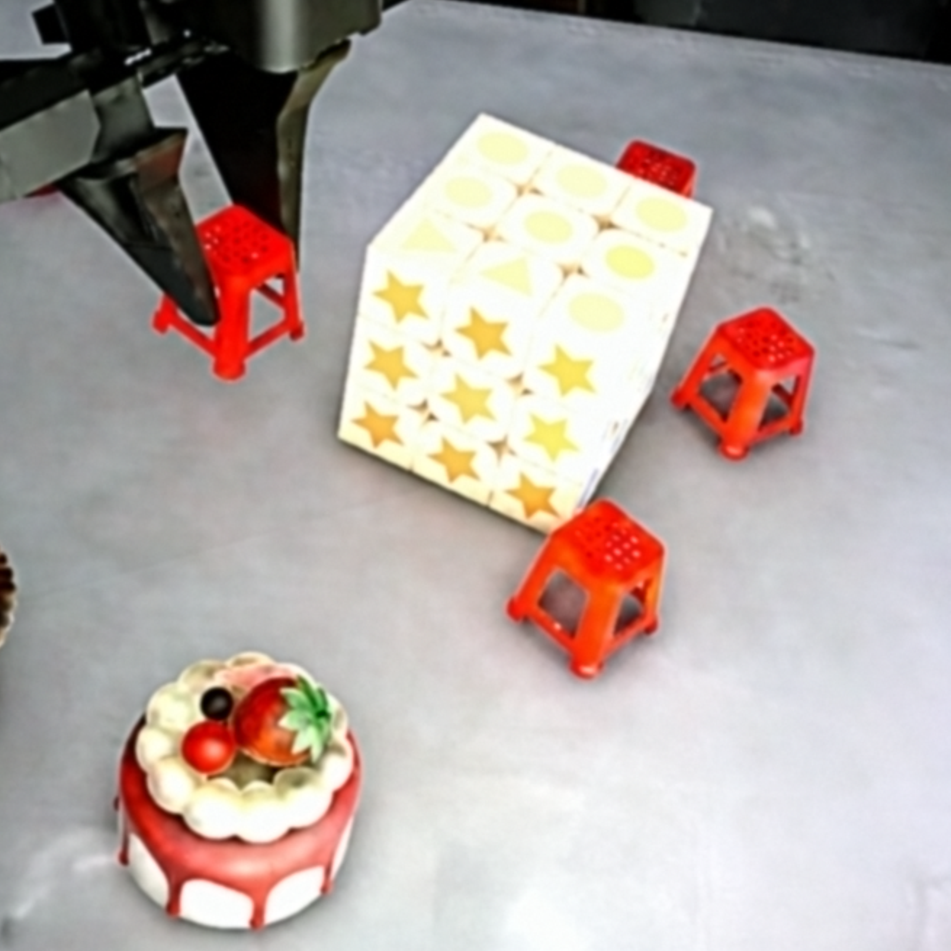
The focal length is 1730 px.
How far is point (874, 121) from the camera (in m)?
0.80
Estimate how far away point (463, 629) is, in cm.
55.9
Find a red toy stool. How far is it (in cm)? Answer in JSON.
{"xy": [247, 230], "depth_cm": 56.1}
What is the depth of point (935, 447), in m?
0.66
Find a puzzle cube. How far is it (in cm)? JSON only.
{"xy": [536, 341], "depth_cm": 53.9}
